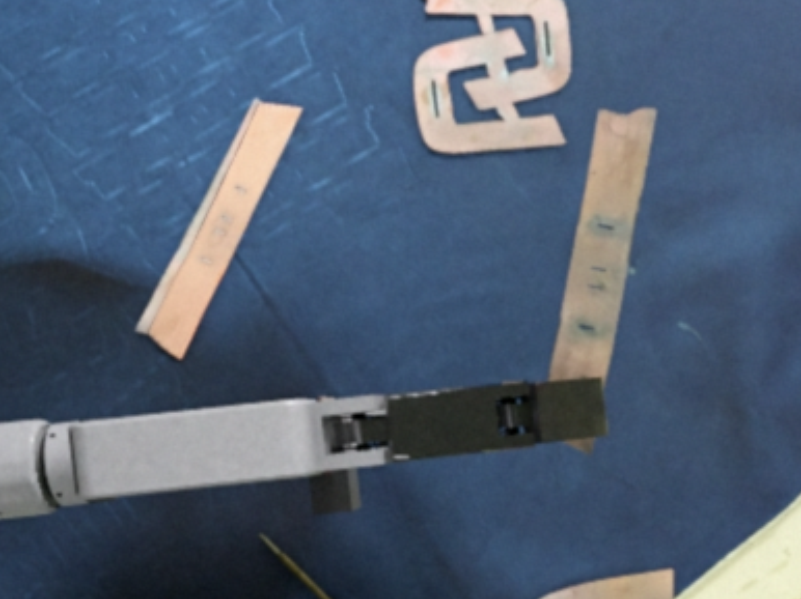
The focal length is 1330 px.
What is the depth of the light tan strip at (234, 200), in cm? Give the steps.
True span ≈ 19.2 cm
Edges: (164, 346), (280, 106)
Span in the image = √((280 − 164)² + (346 − 106)²) = 267 px
Distance = focal length × true span ÷ span in the image = 1330 × 19.2 ÷ 267 = 95.6 cm
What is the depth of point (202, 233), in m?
0.927
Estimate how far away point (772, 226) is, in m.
0.898
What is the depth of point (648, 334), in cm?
88.9
